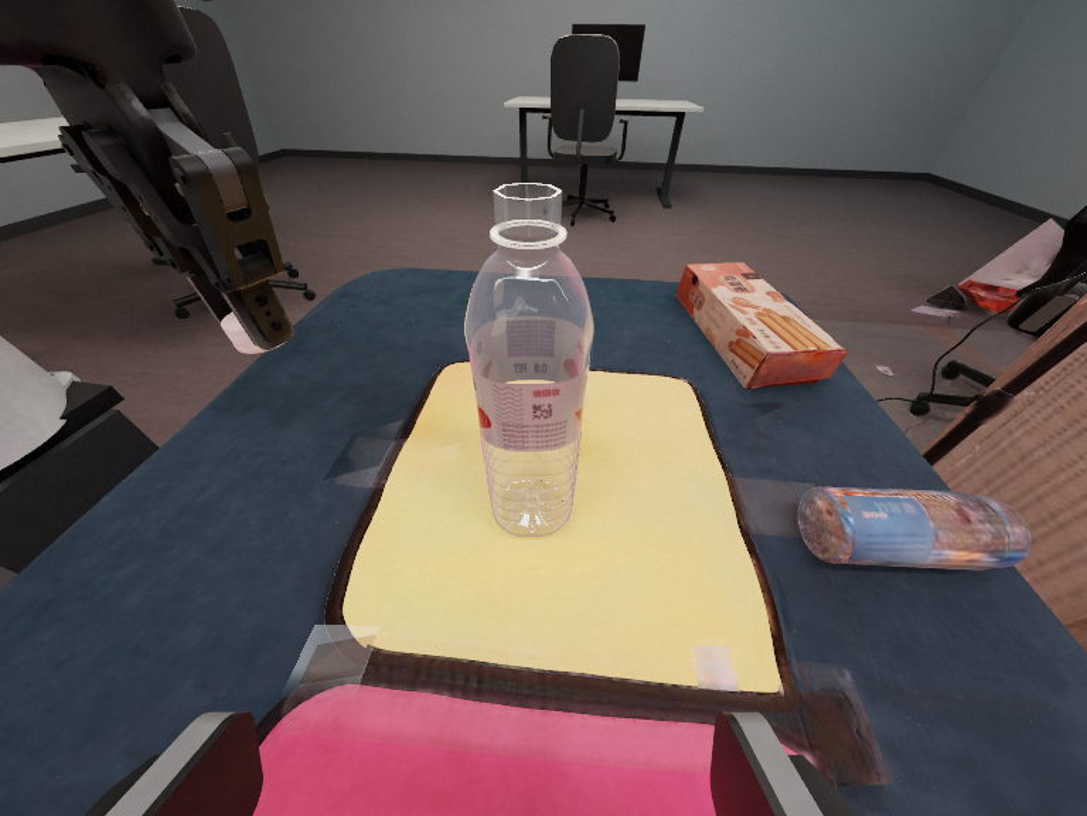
Give me the longest visible dimension of the orange biscuit box. Use metres.
=> Physically, the orange biscuit box is about 0.230 m in length.
What's the minimum gripper opening that fits around the clear water bottle at pixel (515, 323), in metres?
=> The real-world width of the clear water bottle at pixel (515, 323) is close to 0.057 m.
If you measured straight from the yellow cloth at pixel (661, 591) to the clear plastic bottle at pixel (920, 541) with a ruler, what would you get, in metres?
=> The yellow cloth at pixel (661, 591) and the clear plastic bottle at pixel (920, 541) are 0.165 m apart.
how wide would u say the clear plastic bottle at pixel (920, 541) is
Use metres.
=> To fit around the clear plastic bottle at pixel (920, 541), the fingers should spread 0.051 m.
